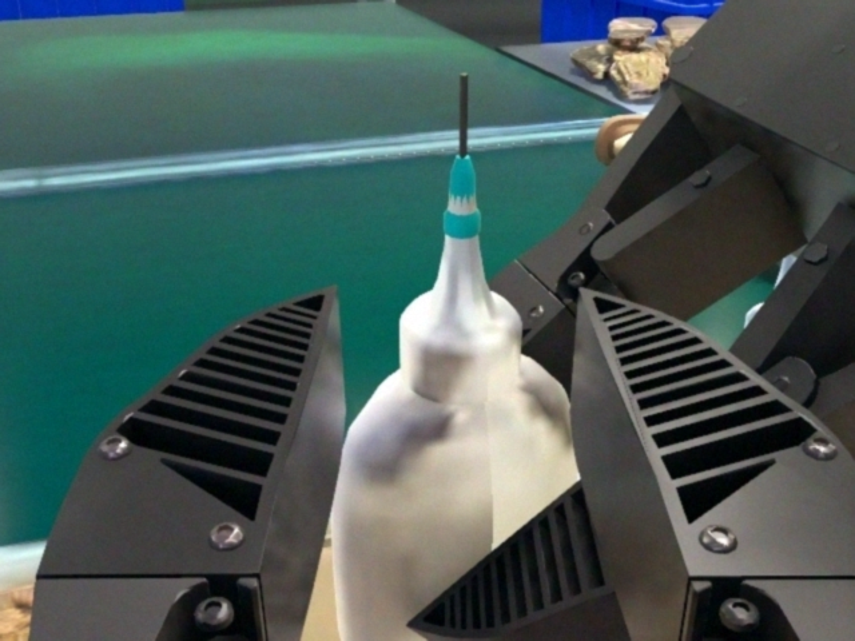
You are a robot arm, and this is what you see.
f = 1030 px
Going by the picture from the wrist, should the gripper shift up or shift down to point at the surface at <26, 494>? Format: JSON
=> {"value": "down"}
The surface at <26, 494> sideways from the fingers: how far in cm? Format: JSON Use signs: + is left.
=> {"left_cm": 14.4}
alignment move for the surface at <381, 366> in cm? Format: JSON Count left and down as positive.
=> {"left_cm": 2.5, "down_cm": 15.2}
the depth at the surface at <28, 417> in cm? Format: JSON
=> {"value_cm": 40.7}
How far to the side of the end effector does the surface at <28, 417> lie in cm? Format: JSON Count left as positive.
=> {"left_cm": 16.2}
To have my jaws aim straight at the surface at <28, 417>, which way in my camera view: up or down? Format: JSON
=> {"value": "down"}
Would the gripper still be short of the surface at <26, 494> after advancing 6 cm in the direction it points? Format: JSON
=> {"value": true}
